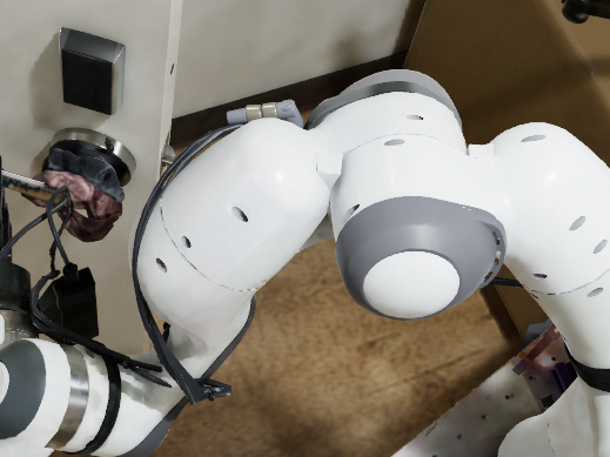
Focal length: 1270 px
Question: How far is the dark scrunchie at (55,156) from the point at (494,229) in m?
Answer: The distance from the dark scrunchie at (55,156) to the point at (494,229) is 0.6 metres.

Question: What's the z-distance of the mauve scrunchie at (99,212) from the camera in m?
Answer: The image puts the mauve scrunchie at (99,212) at a depth of 1.3 metres.

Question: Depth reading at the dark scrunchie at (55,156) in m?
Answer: In this image, the depth of the dark scrunchie at (55,156) is roughly 1.3 metres.

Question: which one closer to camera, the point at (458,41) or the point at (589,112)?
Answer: Between the point at (458,41) and the point at (589,112), the one more in the foreground is the point at (589,112).

